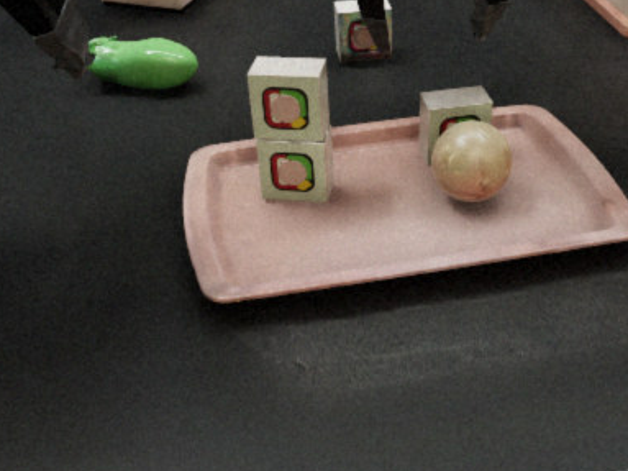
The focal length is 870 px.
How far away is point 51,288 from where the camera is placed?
0.43 meters

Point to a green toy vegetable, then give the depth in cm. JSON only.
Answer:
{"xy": [176, 64], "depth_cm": 57.1}

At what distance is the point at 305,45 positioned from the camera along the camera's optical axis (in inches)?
25.01

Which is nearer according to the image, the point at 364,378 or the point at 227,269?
the point at 364,378

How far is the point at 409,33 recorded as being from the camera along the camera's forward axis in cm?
64.2

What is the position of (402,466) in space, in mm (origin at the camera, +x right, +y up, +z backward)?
(34, -89, -329)

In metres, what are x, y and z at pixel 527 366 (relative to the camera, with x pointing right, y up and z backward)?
(0.092, -0.056, -0.366)

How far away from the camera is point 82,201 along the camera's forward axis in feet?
1.60

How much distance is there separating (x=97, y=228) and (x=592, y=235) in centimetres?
25.5

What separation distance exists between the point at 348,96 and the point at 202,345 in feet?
0.78

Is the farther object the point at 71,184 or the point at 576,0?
the point at 576,0

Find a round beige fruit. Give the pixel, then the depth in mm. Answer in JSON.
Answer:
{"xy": [471, 153], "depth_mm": 429}

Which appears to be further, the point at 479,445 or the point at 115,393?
the point at 115,393

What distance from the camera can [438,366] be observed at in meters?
0.37

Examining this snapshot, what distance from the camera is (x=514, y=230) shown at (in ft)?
1.43

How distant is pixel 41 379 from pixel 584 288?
249 millimetres

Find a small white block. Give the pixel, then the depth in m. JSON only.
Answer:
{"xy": [302, 87], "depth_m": 0.427}

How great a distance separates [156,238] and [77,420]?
123 millimetres

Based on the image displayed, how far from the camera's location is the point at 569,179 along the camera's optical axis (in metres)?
0.47

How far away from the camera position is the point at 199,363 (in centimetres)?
38.1
